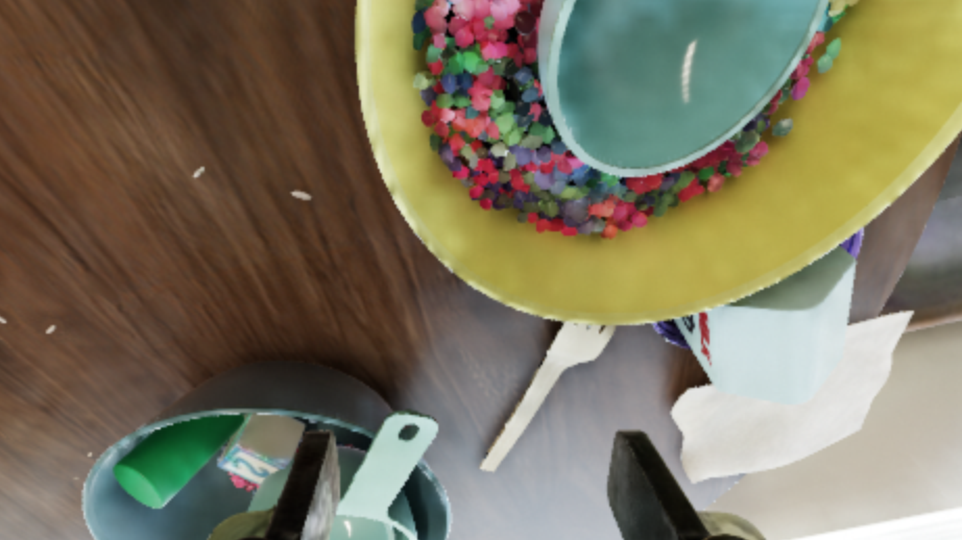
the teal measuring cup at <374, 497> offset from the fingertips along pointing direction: 7.7 centimetres.
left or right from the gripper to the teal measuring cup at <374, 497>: Left.
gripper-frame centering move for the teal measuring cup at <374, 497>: Left: 3.7 centimetres and down: 8.5 centimetres.
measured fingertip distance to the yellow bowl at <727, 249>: 12.8 centimetres.
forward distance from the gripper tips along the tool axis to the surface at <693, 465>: 16.8 centimetres.
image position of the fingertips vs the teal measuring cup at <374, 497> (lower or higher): Higher.
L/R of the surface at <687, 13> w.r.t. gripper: Right.
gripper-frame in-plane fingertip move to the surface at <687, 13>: Right: 7.0 centimetres and up: 10.6 centimetres.
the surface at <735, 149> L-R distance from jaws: Right: 9.7 centimetres.
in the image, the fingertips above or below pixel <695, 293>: Below.
